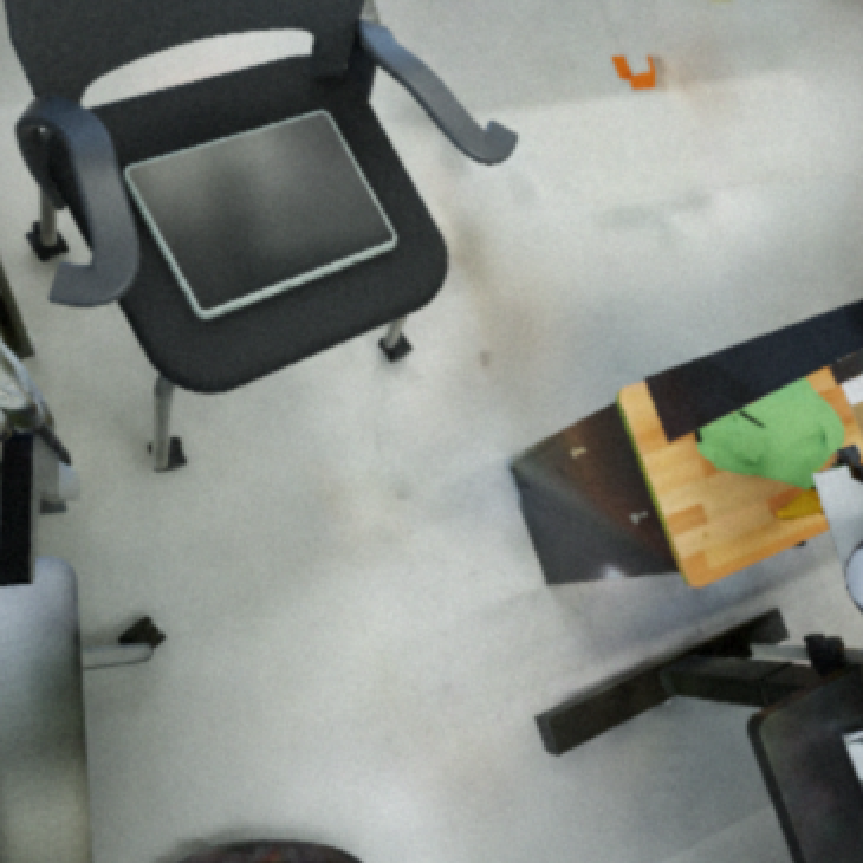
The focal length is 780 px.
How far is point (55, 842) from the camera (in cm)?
78.2
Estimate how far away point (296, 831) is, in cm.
134.5
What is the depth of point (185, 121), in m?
1.06
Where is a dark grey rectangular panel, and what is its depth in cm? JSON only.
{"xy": [221, 204], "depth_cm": 103.5}
